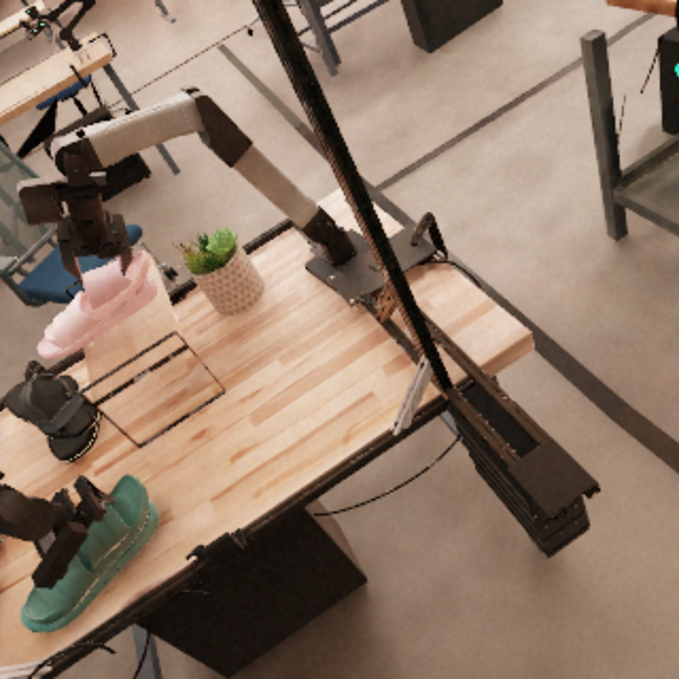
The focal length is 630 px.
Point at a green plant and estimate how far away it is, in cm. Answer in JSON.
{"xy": [236, 293], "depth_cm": 138.8}
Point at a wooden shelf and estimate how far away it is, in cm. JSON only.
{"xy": [105, 366], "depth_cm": 121.3}
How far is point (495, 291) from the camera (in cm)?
236.5
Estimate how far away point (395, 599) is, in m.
1.713
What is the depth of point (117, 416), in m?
1.337
